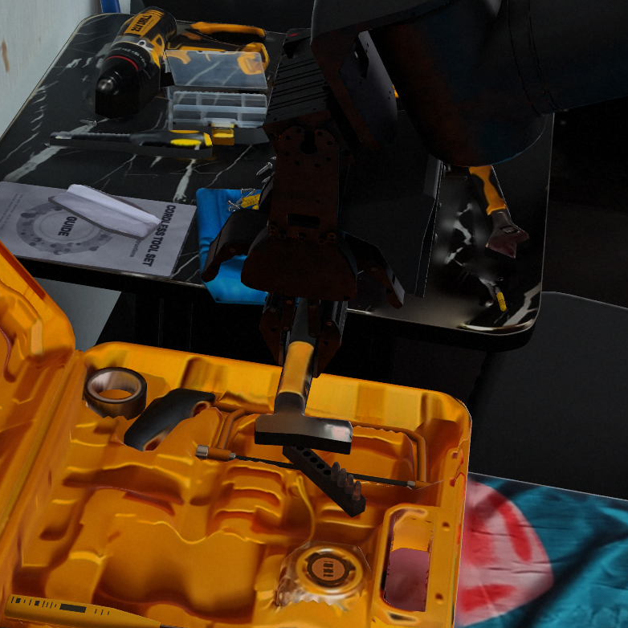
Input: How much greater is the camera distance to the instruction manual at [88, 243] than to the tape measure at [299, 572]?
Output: 34.8 centimeters
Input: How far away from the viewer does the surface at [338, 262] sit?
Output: 97.3 centimeters
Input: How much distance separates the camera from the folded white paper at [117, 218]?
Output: 137.4 centimeters
